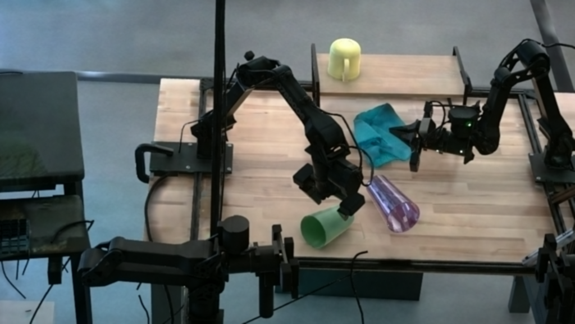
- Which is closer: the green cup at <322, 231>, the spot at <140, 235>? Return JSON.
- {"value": "green cup at <322, 231>"}
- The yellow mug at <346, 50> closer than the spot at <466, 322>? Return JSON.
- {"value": true}
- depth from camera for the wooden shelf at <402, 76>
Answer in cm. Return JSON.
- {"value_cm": 339}
